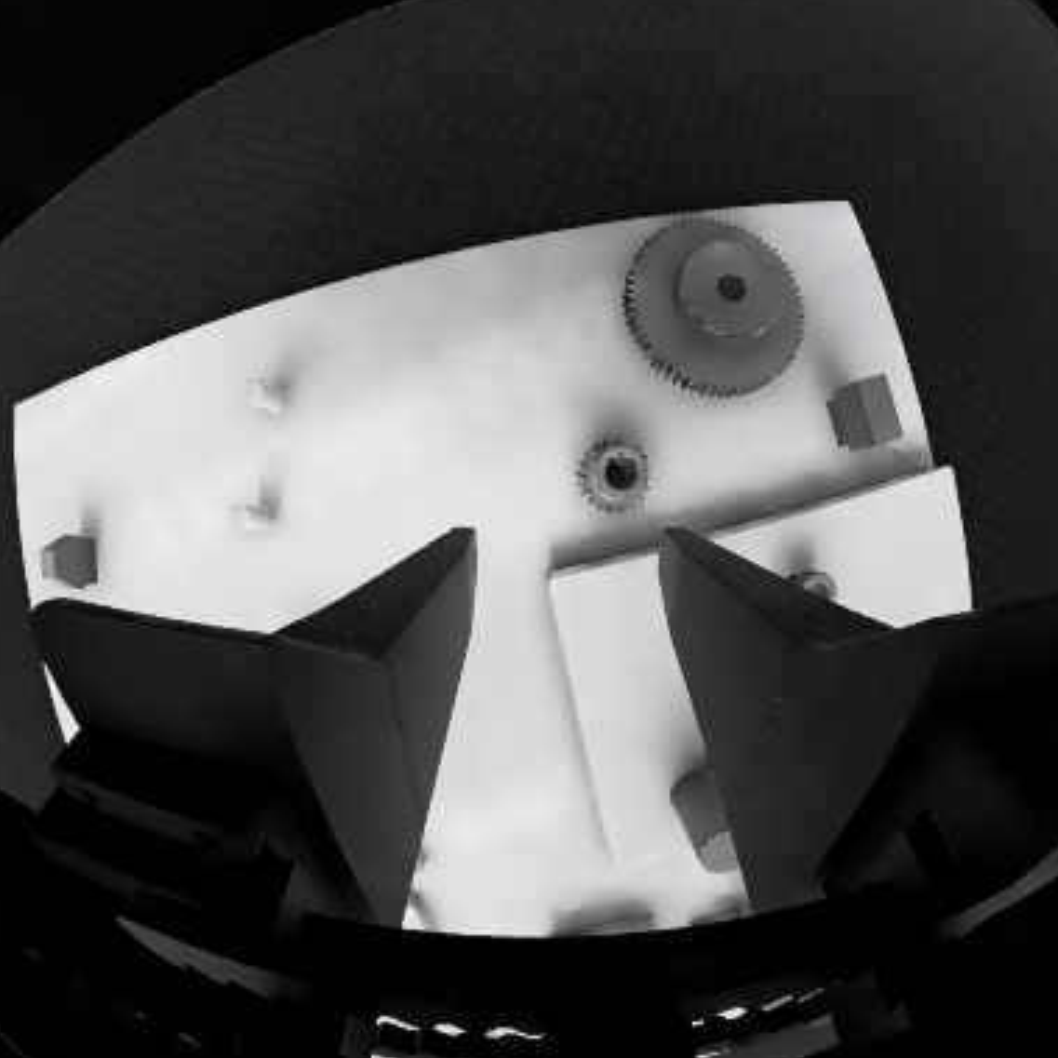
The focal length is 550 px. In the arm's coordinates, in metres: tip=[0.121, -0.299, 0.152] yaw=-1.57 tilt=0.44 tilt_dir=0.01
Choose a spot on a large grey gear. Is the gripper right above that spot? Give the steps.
Large grey gear: at (749, 330)
Spot straight below the gripper: (557, 538)
Gap right in the picture ≈ 0.058 m
Gap up in the picture ≈ 0.062 m
Picture right, in the arm's axes = (cos(yaw), sin(yaw)) = (cos(-1.57), sin(-1.57)) = (0.001, -1.000)
Picture up, in the arm's axes = (-sin(yaw), cos(yaw)) = (1.000, 0.001)
Move = gap right × picture right + gap up × picture up = 0.058 × (0.001, -1.000) + 0.062 × (1.000, 0.001) = (0.062, -0.058) m
Goal = tip + move = (0.121, -0.299) + (0.062, -0.058) = (0.183, -0.357) m
Distance to move = √(0.062² + (-0.058)²) = 0.085 m
Lined up (within 0.02 m)? 0.085 ≥ 0.02, so no
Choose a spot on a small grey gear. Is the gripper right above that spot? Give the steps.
Small grey gear: at (629, 456)
Spot straight below the gripper: (557, 538)
Gap right in the picture ≈ 0.019 m
Gap up in the picture ≈ 0.023 m
Picture right, in the arm's axes = (cos(yaw), sin(yaw)) = (cos(-1.57), sin(-1.57)) = (0.001, -1.000)
Picture up, in the arm's axes = (-sin(yaw), cos(yaw)) = (1.000, 0.001)
Move = gap right × picture right + gap up × picture up = 0.019 × (0.001, -1.000) + 0.023 × (1.000, 0.001) = (0.023, -0.019) m
Goal = tip + move = (0.121, -0.299) + (0.023, -0.019) = (0.144, -0.318) m
Distance to move = √(0.023² + (-0.019)²) = 0.030 m
Lined up (within 0.02 m)? 0.030 ≥ 0.02, so no
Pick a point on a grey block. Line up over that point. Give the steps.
Grey block: at (855, 422)
Spot straight below the gripper: (557, 538)
Gap right in the picture ≈ 0.095 m
Gap up in the picture ≈ 0.034 m
Picture right, in the arm's axes = (cos(yaw), sin(yaw)) = (cos(-1.57), sin(-1.57)) = (0.001, -1.000)
Picture up, in the arm's axes = (-sin(yaw), cos(yaw)) = (1.000, 0.001)
Move = gap right × picture right + gap up × picture up = 0.095 × (0.001, -1.000) + 0.034 × (1.000, 0.001) = (0.034, -0.095) m
Goal = tip + move = (0.121, -0.299) + (0.034, -0.095) = (0.155, -0.394) m
Distance to move = √(0.034² + (-0.095)²) = 0.101 m
Already lined up (within 0.02 m)? 0.101 ≥ 0.02, so no
